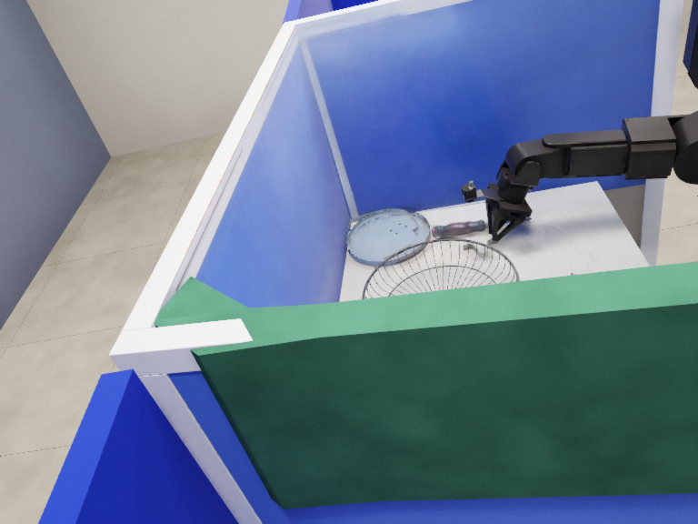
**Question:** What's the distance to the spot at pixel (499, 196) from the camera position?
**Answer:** Roughly 1.221 m

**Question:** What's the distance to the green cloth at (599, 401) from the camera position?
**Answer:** Roughly 0.499 m

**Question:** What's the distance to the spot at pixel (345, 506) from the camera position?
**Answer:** Roughly 0.667 m

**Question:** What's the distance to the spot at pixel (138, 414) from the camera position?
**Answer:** Roughly 0.513 m

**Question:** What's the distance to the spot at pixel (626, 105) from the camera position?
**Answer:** Roughly 1.266 m

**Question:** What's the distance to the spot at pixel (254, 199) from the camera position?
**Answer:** Roughly 0.858 m

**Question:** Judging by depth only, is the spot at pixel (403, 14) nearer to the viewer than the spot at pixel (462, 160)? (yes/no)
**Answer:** Yes

